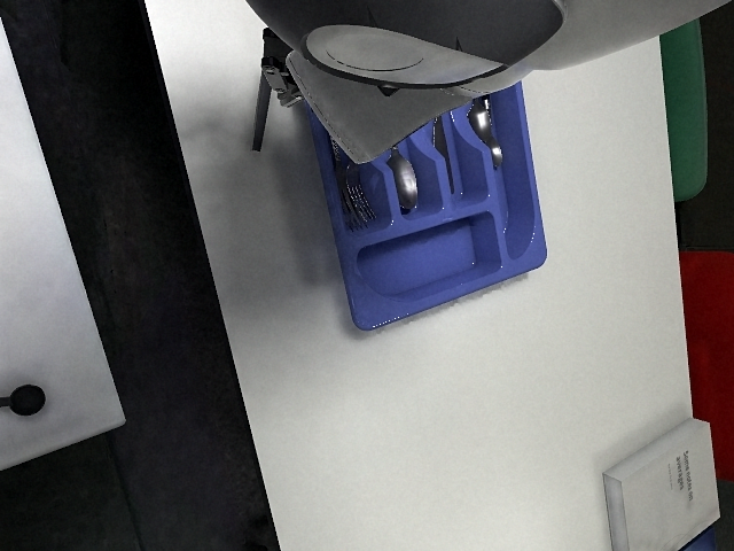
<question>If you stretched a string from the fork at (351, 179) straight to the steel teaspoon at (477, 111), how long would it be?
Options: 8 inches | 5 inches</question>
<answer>8 inches</answer>
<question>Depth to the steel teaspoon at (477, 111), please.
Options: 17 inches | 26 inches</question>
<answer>26 inches</answer>
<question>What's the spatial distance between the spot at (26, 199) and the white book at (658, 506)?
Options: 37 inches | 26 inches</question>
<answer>37 inches</answer>
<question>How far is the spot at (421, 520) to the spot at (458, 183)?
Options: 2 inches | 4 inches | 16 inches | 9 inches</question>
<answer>16 inches</answer>
